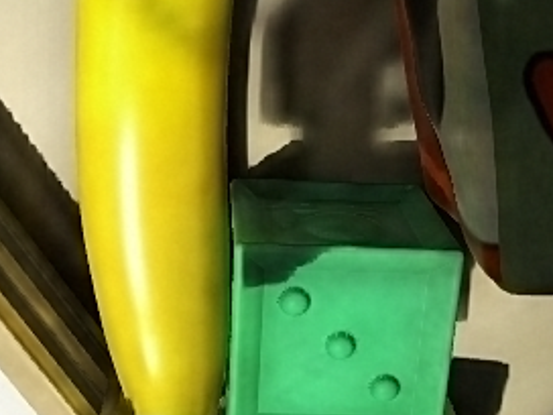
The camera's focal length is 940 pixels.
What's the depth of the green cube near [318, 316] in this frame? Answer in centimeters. Around 22.4 centimeters
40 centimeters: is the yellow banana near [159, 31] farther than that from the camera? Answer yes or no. No
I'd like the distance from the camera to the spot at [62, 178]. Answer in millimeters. Around 261 millimeters
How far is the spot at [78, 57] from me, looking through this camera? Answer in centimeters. Around 22.3 centimeters
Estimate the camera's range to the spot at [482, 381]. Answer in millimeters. Around 289 millimeters
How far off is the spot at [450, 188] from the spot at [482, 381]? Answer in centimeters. Around 8.3 centimeters
